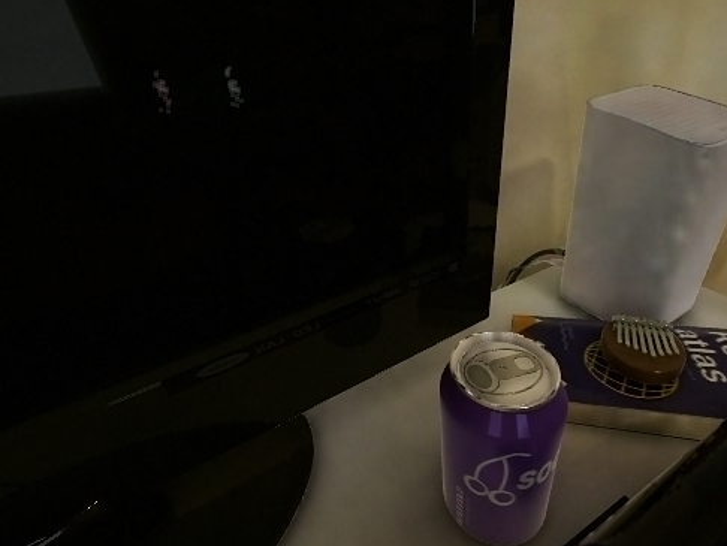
[request] So how far away from us is the white box located at [673, 196] in this picture? Reply in plain English.
[reply] About 28.4 cm.
[request] Give the depth of point [612, 33] relative to the camera. Reply in plain English.
[reply] I'd say 43.0 cm.
[request] From where the camera is, is point [570, 47] the more distant one compared to point [397, 334]?
[reply] Yes
[request] In this picture, how far from the camera is point [530, 57]? Reply in plain English.
[reply] 40.0 cm or so.
[request] Given point [391, 424] and the purple soda can located at [477, 401], return the one closer to the camera. Reply in plain English.
[reply] the purple soda can located at [477, 401]
